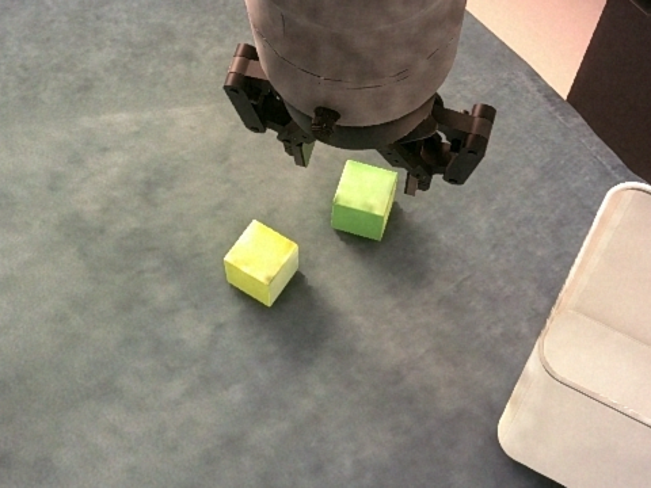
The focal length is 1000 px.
Does the point at (x=243, y=202) appear deeper in the image than the point at (x=640, y=45)?
Nope

Does the point at (x=22, y=75) appear deeper in the image than the yellow cube at (x=263, y=263)?
Yep

Judging from the image, how far is the yellow cube at (x=263, y=263) from the green cube at (x=361, y=180)? Report lengths in mm. Number only.
87

What is the depth value of the point at (x=624, y=259)? Report lengths in mm. Number only.
572

How distant is the point at (x=380, y=434) from the point at (x=640, y=45)? Report lengths in mm. Number only.
469

What's the camera depth reading for the green cube at (x=361, y=180)? Report lengths in mm. Number only.
655

Camera distance of the point at (x=380, y=434)? Report lengths in mm. Number only.
616

How far back from the lens is the point at (x=590, y=273)? Report lengths in mm. Number only.
599

